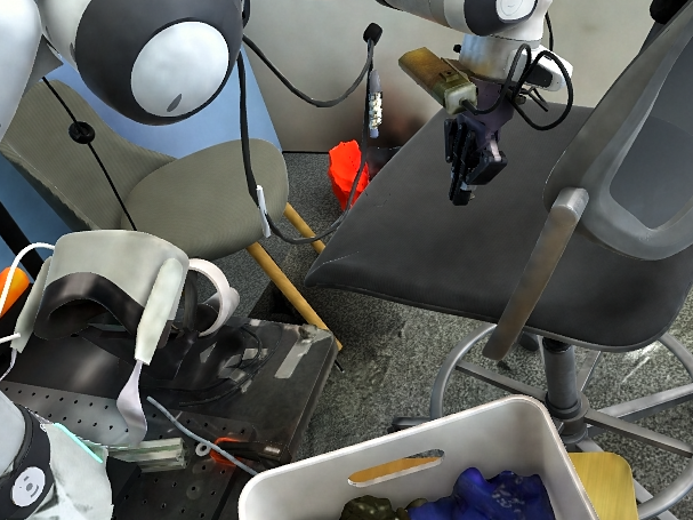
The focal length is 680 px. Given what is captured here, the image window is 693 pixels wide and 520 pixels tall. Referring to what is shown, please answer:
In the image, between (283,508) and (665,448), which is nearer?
(283,508)

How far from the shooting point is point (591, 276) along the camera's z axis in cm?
83.2

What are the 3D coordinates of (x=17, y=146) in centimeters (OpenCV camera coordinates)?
(-73.0, -25.1, 151.1)

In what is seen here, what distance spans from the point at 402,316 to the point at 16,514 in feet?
4.46

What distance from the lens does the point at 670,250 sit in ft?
2.17

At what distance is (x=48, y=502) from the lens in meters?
0.65

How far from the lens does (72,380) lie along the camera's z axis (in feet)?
3.06

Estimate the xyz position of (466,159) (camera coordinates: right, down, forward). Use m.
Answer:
(0.152, -0.127, 0.862)

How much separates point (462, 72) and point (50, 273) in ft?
1.71

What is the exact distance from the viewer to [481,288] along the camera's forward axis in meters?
0.84

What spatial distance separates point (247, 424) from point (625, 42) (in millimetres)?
1632

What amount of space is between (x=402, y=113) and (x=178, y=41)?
201.0 centimetres

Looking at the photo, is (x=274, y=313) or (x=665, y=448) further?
(x=274, y=313)

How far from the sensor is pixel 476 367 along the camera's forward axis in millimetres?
1396

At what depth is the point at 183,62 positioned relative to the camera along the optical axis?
412 millimetres

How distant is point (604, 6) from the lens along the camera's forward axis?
184.9 centimetres

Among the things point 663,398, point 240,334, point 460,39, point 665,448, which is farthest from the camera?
point 460,39
